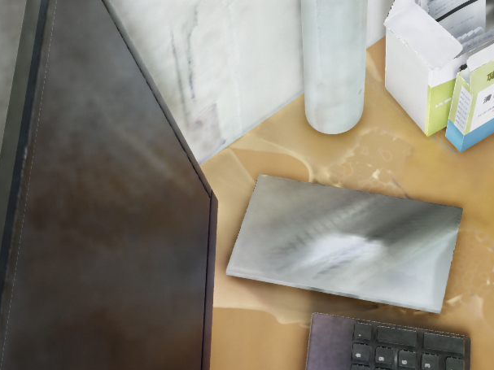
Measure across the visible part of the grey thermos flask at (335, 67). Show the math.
True size ≈ 5.4 cm
Edges: (303, 67), (365, 67)
Apparent size = 365 - 303 = 62 px
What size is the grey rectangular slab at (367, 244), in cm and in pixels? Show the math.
True size ≈ 18.5 cm
Edges: (242, 222), (451, 260)
Apparent size = √((451 - 242)² + (260 - 222)²) = 212 px
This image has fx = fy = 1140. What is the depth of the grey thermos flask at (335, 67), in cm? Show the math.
Distance = focal length × true size / apparent size = 1140 × 5.4 / 62 = 99.3 cm
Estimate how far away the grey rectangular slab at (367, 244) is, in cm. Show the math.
Distance = focal length × true size / apparent size = 1140 × 18.5 / 212 = 99.5 cm
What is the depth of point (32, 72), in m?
0.58
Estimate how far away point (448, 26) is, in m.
1.04
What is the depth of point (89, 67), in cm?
65.4
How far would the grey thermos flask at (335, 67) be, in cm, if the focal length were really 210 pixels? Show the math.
Distance = focal length × true size / apparent size = 210 × 5.4 / 62 = 18.3 cm
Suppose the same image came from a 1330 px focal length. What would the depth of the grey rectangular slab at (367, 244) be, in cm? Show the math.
Distance = focal length × true size / apparent size = 1330 × 18.5 / 212 = 116.1 cm
